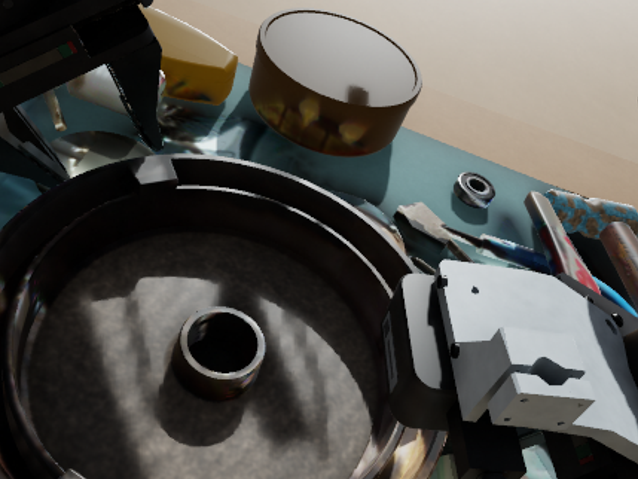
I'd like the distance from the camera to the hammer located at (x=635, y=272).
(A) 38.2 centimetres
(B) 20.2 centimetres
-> (A) 38.2 centimetres
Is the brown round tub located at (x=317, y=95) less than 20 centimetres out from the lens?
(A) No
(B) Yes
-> (A) No
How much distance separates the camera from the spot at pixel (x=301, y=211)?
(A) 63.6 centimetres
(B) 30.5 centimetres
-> (B) 30.5 centimetres
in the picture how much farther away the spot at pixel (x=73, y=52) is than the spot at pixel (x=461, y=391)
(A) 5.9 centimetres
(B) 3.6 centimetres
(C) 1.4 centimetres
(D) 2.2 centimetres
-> (A) 5.9 centimetres
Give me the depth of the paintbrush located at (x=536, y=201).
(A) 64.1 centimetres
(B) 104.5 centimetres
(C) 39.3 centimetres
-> (C) 39.3 centimetres
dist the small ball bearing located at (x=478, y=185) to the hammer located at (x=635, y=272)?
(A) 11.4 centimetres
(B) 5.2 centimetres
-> (A) 11.4 centimetres
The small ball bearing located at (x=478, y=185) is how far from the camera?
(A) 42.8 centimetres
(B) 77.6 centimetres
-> (A) 42.8 centimetres
